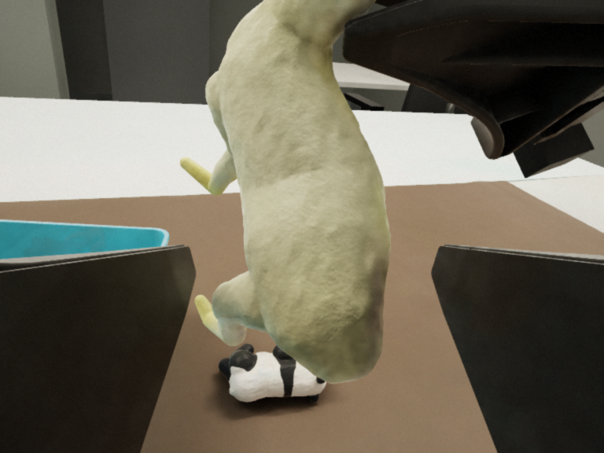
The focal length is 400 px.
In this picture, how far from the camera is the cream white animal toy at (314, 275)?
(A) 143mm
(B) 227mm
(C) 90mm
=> (C)
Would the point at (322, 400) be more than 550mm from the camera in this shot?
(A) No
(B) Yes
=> (A)
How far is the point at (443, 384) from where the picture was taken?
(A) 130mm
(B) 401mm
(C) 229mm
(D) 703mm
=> (B)
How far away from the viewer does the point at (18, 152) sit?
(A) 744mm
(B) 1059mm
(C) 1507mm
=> (A)
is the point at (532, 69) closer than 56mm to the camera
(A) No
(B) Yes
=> (A)
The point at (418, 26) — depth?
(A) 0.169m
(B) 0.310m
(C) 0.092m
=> (C)
